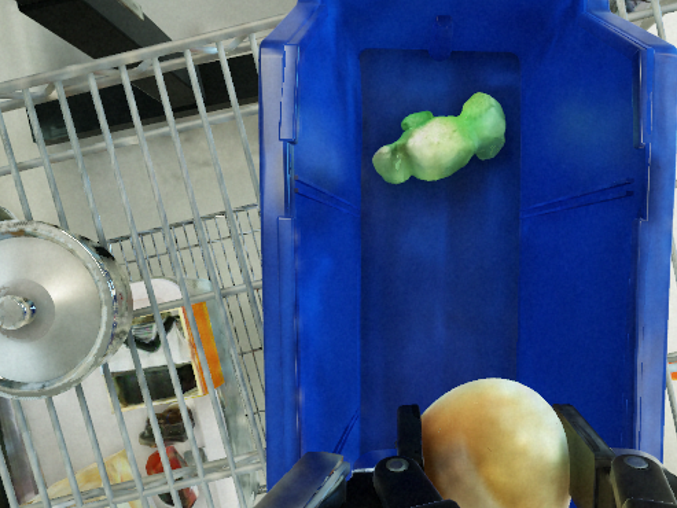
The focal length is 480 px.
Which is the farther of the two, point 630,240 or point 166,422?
point 166,422

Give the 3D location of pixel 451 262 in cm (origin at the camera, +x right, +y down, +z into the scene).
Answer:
(6.9, 0.5, 28.2)

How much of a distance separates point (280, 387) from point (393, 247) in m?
0.14

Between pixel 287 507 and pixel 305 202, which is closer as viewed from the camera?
pixel 287 507

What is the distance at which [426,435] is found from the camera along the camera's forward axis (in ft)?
0.45

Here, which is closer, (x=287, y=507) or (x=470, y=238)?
(x=287, y=507)

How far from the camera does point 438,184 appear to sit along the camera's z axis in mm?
284

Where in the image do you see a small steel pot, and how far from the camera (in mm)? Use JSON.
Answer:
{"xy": [121, 302], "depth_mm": 293}

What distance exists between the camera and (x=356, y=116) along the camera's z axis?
0.924 ft

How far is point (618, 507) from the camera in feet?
0.31

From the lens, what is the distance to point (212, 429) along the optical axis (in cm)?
74.3

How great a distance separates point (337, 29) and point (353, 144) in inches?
2.27

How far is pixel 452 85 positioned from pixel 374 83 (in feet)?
0.15

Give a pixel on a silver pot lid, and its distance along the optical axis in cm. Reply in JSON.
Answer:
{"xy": [39, 304], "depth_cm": 28.4}

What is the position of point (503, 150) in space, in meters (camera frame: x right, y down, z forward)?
(0.100, -0.062, 0.279)

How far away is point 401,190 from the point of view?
0.940 ft

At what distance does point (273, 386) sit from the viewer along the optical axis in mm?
164

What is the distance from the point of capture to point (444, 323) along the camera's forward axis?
282 mm

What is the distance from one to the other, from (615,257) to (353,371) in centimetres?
15.8

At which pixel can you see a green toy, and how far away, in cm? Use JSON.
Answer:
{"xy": [482, 122], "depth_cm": 25.5}
